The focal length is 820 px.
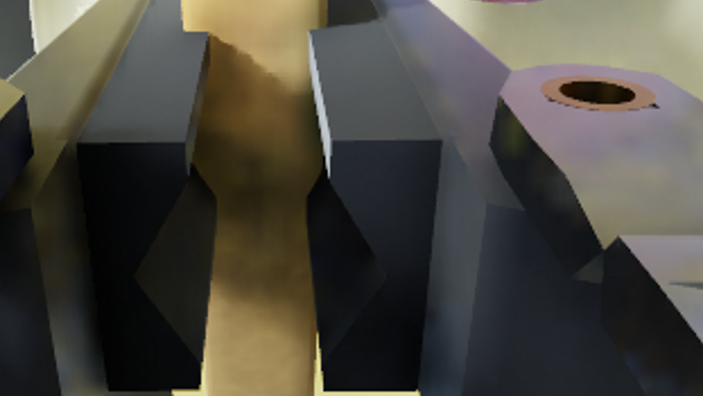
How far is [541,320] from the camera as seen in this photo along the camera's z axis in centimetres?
4.8

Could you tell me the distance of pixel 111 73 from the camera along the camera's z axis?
6.8cm

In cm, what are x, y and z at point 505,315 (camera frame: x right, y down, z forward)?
(0.8, 0.7, 4.8)

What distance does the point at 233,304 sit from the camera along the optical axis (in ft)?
0.321

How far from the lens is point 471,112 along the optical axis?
0.059 m

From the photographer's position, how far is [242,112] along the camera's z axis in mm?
85

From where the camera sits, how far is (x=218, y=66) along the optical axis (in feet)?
0.271

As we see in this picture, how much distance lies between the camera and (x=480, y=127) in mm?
56

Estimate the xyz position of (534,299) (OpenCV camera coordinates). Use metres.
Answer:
(0.010, 0.006, 0.048)

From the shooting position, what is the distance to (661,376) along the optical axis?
3.0 centimetres

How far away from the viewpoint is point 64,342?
50mm
